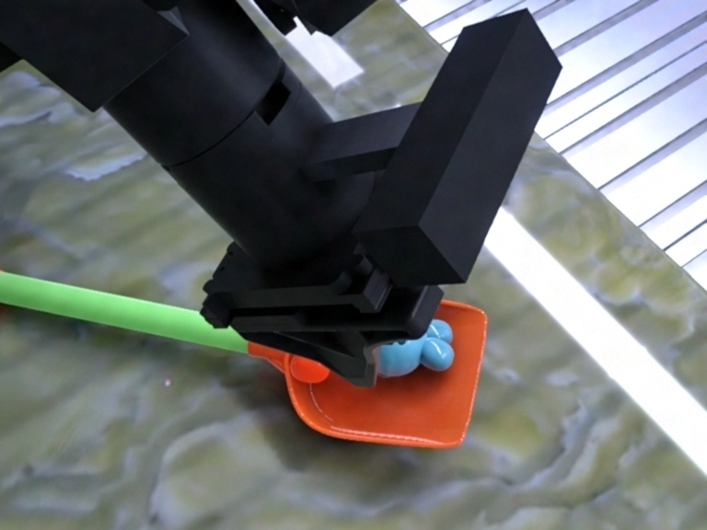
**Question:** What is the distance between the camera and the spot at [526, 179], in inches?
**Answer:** 25.5

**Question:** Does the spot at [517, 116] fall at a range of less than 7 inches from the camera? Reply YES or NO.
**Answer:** NO

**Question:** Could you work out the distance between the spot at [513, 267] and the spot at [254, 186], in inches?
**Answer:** 13.1

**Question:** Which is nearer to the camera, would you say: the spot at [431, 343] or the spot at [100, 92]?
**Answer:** spot at [100, 92]

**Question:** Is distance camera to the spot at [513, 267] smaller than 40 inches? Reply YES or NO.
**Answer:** YES

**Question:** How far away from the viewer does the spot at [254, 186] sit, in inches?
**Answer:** 12.1

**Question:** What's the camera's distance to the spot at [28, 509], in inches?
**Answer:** 20.5

